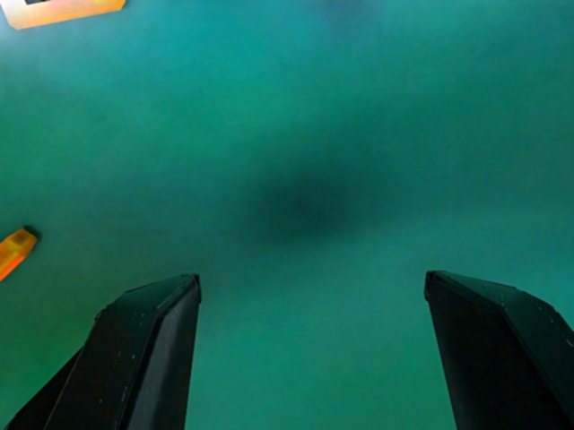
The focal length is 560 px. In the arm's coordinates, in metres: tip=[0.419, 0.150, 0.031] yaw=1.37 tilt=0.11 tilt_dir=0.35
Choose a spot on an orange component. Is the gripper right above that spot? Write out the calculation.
Orange component: at (21, 238)
Going straight down, the gripper lands at: (299, 211)
Gap right in the image ≈ -0.062 m
Gap up in the image ≈ -0.002 m
Image right, in the arm's axes = (cos(yaw), sin(yaw)) = (cos(1.37), sin(1.37)) = (0.199, 0.980)
Image up, in the arm's axes = (-sin(yaw), cos(yaw)) = (-0.980, 0.199)
Move = gap right · image right + gap up · image up = -0.062 · (0.199, 0.980) + (-0.002) · (-0.980, 0.199) = (-0.010, -0.061) m
Goal = tip + move = (0.419, 0.150) + (-0.010, -0.061) = (0.409, 0.089) m
Distance to move = √((-0.010)² + (-0.061)²) = 0.062 m
Lined up (within 0.02 m)? 0.062 ≥ 0.02, so no
